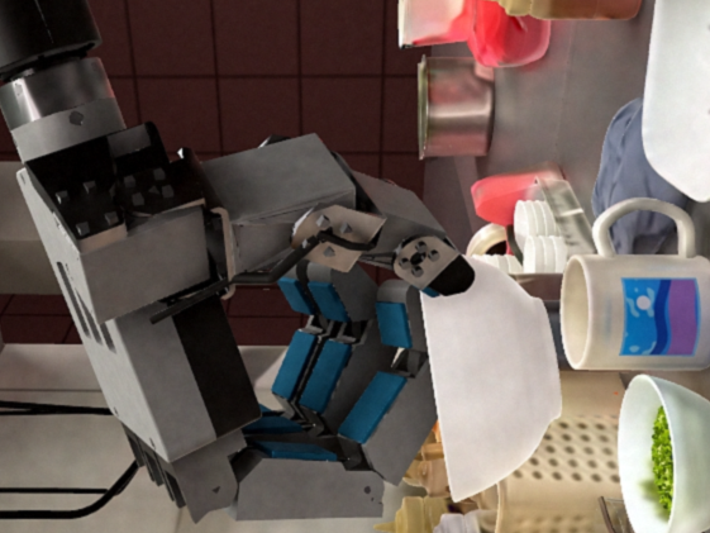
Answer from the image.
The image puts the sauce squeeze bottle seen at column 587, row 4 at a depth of 0.767 m.
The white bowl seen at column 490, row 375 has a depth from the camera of 0.335 m.
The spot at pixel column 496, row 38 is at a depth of 1.166 m.
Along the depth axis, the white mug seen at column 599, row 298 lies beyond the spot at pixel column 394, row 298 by 0.238 m.
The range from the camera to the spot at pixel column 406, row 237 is 0.307 m.
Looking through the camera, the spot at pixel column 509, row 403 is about 0.338 m away.
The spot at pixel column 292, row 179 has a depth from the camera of 0.281 m.
